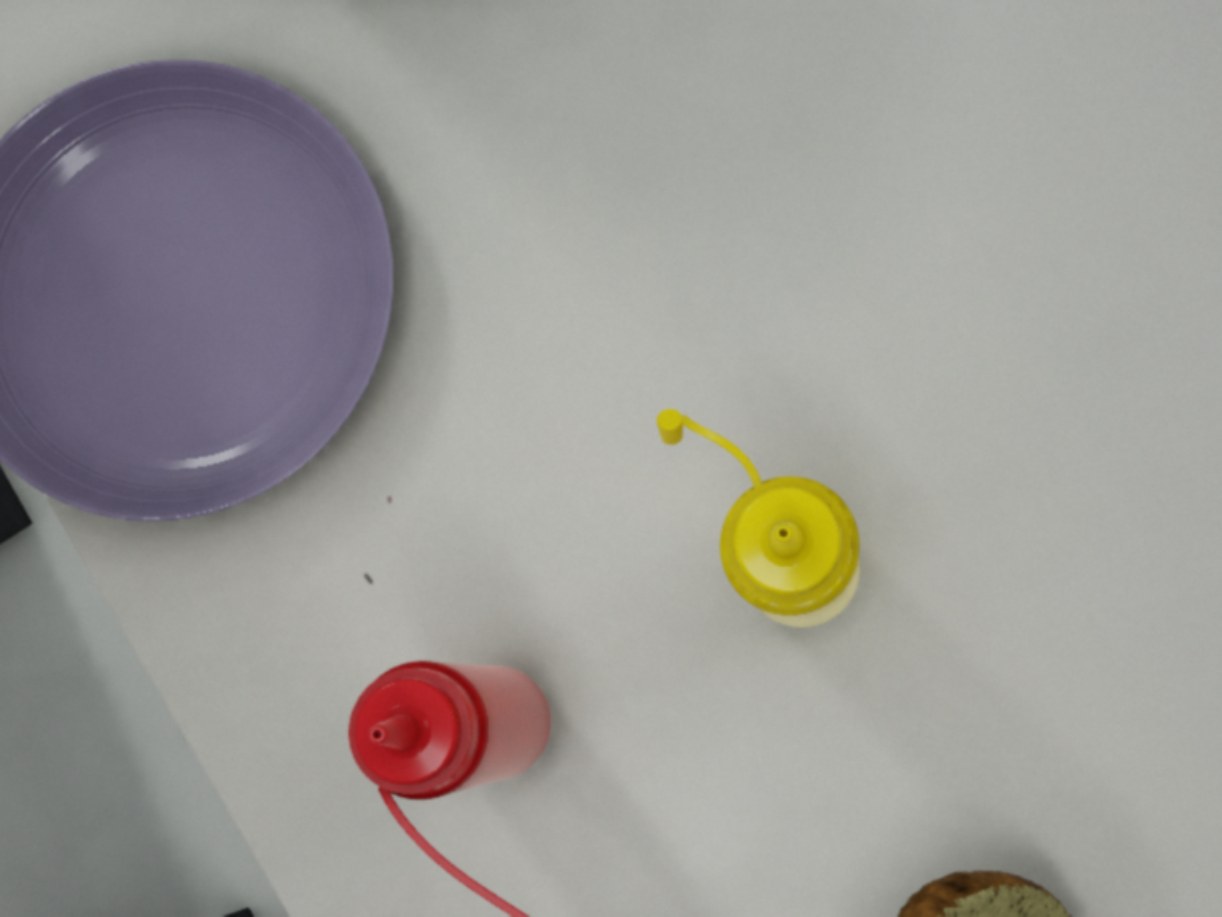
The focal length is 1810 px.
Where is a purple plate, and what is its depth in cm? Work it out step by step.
Pixel: (194, 330)
Endpoints: (164, 60), (164, 520)
Apparent span = 520 − 60 = 460 px
Actual span ≈ 19.6 cm
Distance = focal length × actual span / apparent span = 1810 × 19.6 / 460 = 77.1 cm
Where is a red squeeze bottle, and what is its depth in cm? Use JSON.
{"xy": [505, 742], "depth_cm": 64.7}
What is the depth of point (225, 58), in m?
0.793
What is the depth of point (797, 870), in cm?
73.0
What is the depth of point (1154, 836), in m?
0.720
